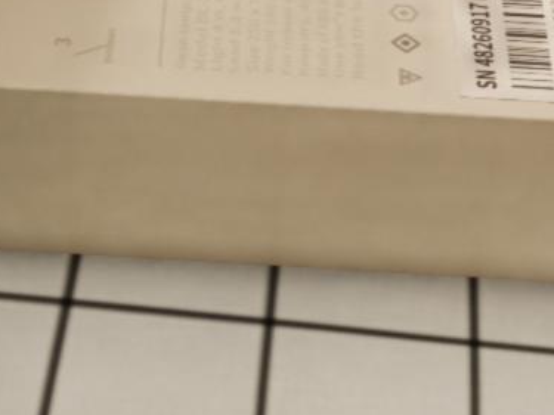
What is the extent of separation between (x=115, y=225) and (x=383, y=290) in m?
0.065

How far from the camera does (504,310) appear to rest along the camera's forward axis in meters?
0.437

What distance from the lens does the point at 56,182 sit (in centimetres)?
42.1

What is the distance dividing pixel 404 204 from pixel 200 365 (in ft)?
0.195

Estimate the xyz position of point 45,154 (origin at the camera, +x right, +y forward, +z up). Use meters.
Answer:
(-0.052, 0.415, 0.012)

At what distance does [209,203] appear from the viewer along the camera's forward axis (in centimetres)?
42.6

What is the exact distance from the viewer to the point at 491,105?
1.335 ft

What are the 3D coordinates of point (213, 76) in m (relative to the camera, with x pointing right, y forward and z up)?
(-0.014, 0.407, 0.029)

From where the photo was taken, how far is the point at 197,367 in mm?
419

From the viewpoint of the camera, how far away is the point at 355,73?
41.1cm

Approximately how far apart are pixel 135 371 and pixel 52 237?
4.1 cm

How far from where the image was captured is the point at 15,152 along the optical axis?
0.415 meters

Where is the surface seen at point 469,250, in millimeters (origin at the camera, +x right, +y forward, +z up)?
(45, 436, -10)

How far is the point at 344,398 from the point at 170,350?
0.041 meters

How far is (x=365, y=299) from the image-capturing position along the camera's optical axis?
43.7 centimetres

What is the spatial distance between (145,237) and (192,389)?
4.1 centimetres

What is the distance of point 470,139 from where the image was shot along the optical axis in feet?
1.345

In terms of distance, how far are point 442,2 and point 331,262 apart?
0.067m
